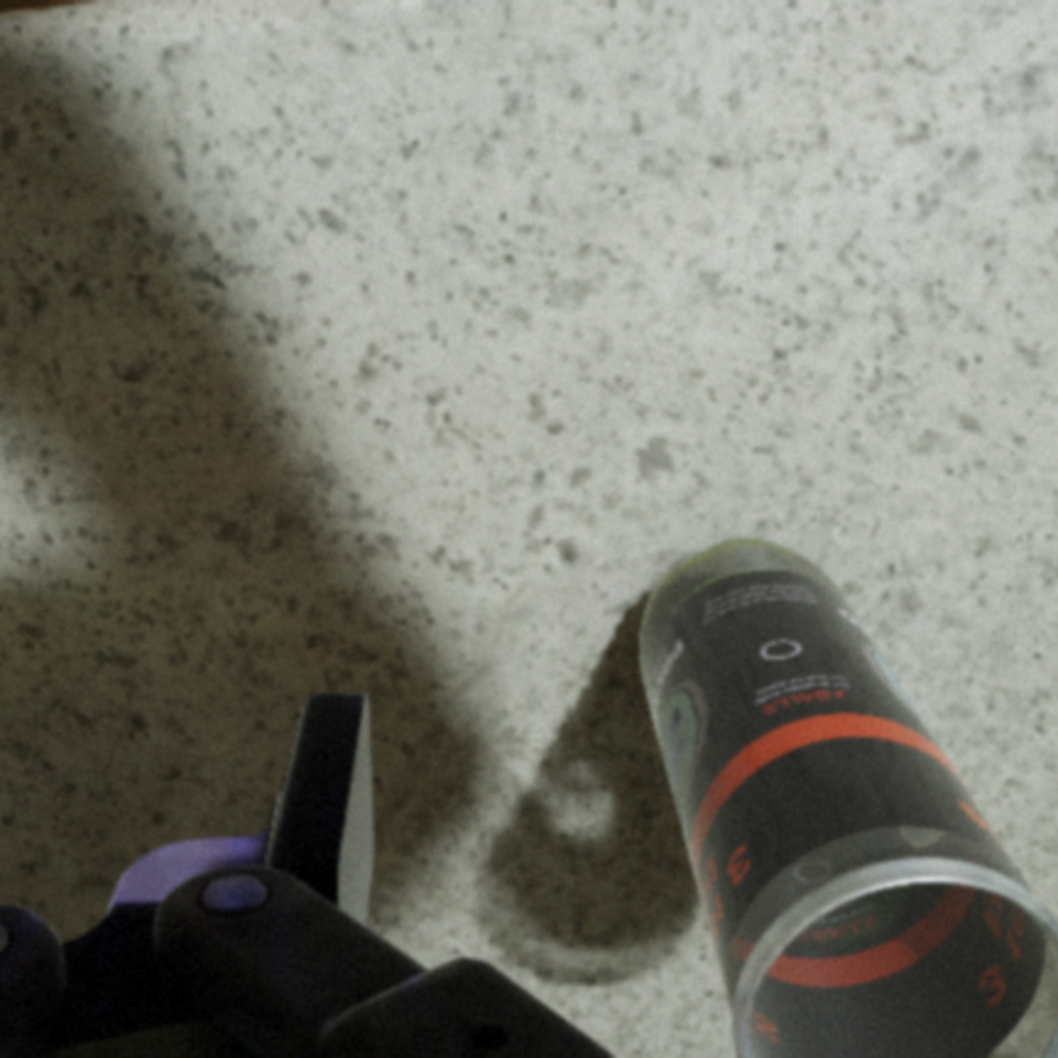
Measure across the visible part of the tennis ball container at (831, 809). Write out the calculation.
True size ~ 7.1 cm
Edge pixels: (688, 851), (962, 782)
Apparent size = sqrt((962 - 688)**2 + (851 - 782)**2) = 283 px
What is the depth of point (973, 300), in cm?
47.9
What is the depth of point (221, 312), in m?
0.47
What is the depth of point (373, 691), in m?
0.52
